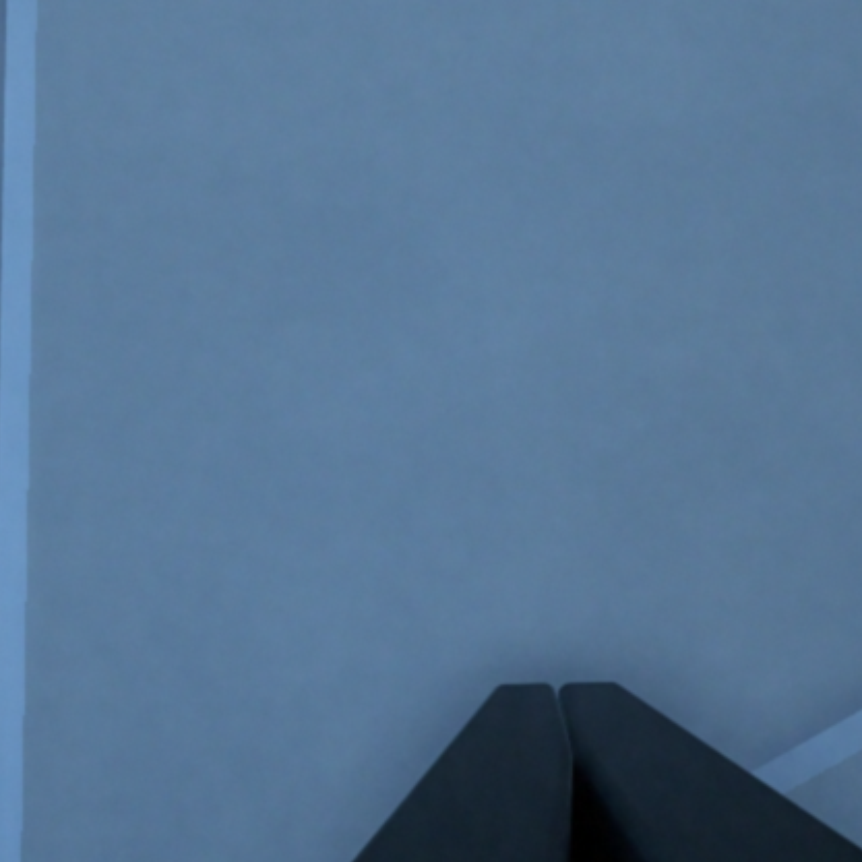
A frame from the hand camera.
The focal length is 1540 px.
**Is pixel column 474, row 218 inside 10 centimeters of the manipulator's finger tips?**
Yes

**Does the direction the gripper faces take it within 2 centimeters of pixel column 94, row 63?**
No

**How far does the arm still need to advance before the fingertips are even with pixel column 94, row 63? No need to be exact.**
Approx. 5 centimeters

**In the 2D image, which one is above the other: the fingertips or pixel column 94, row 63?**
Pixel column 94, row 63

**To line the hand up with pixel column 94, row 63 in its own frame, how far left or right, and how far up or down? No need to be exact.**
Left: 4 centimeters / up: 4 centimeters

